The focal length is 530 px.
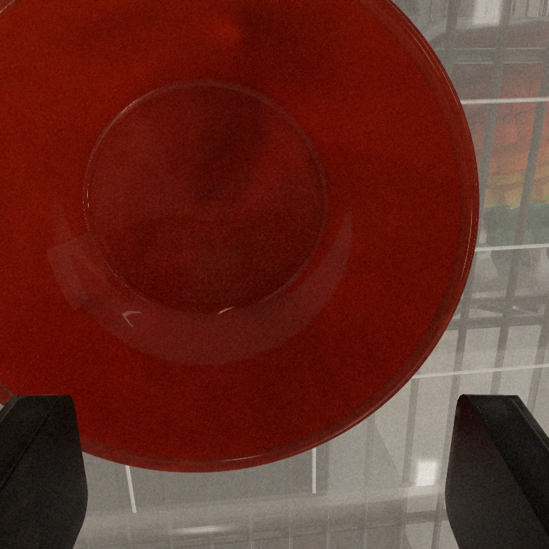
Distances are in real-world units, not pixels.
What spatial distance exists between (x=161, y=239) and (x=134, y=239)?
10 millimetres

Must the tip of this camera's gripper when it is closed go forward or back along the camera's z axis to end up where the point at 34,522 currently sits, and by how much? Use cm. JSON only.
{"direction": "back", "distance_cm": 1.8}

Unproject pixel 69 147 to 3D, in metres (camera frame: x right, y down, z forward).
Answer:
(-0.069, -0.043, 0.178)

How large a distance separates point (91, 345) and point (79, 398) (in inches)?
0.81

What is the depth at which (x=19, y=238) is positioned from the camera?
6.88 inches

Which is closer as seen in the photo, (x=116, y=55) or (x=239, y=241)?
(x=116, y=55)

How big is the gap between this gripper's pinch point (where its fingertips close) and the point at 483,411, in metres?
0.031

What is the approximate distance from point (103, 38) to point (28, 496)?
0.444ft

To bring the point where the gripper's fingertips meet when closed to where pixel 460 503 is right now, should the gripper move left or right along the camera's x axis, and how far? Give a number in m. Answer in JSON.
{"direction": "right", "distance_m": 0.027}

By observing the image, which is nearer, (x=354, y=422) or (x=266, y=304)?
(x=354, y=422)

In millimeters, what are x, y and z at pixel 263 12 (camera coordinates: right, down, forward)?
(-3, -75, 152)

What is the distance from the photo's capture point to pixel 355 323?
19.4 cm

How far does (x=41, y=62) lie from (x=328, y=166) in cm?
9.9

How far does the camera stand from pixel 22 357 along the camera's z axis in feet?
0.553

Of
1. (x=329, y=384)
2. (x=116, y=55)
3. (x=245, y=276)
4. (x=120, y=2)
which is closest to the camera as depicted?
(x=120, y=2)

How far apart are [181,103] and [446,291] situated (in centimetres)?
10.9

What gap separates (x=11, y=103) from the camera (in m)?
0.152

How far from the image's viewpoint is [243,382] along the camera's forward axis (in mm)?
200

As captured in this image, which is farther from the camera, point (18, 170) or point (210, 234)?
point (210, 234)

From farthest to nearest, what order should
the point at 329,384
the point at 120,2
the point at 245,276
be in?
the point at 245,276 → the point at 329,384 → the point at 120,2

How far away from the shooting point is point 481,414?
66 millimetres

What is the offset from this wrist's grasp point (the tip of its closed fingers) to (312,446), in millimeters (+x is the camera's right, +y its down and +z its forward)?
(14, 35, 100)

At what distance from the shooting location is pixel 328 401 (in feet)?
0.607

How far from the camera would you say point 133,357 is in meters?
0.197

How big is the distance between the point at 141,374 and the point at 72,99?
0.097m

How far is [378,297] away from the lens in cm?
19.0

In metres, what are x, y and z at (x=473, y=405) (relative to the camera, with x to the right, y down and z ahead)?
(0.026, 0.017, 0.068)
